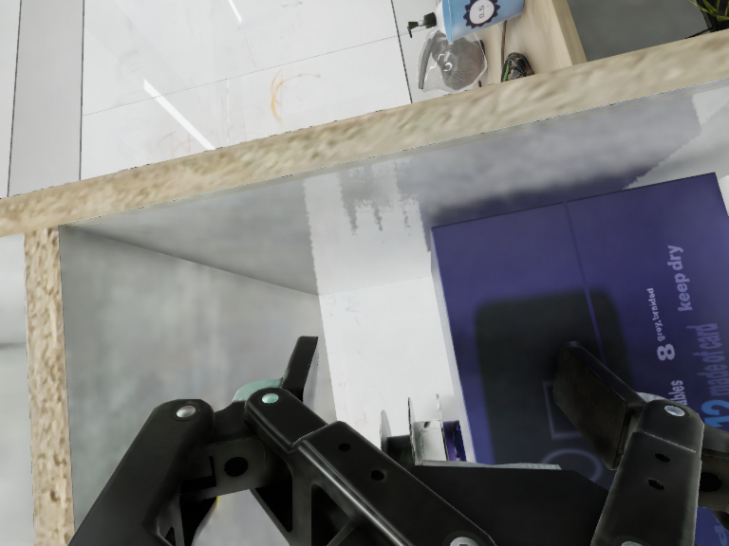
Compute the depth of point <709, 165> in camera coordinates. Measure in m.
0.174m.
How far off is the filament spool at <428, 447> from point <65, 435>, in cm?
85.1cm.
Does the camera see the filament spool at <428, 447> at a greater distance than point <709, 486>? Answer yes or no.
Yes.
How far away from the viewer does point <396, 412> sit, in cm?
114.5cm.
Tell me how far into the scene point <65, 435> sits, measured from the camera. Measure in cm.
11.5cm.
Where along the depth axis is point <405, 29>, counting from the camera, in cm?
140.8cm.
